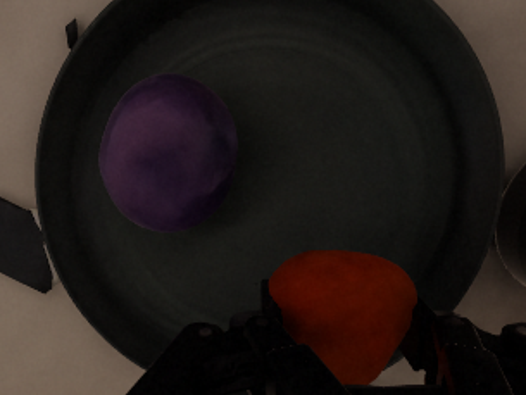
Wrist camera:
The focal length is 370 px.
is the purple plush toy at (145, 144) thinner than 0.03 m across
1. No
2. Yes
1
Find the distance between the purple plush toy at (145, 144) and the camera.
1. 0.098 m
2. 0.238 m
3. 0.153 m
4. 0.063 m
3
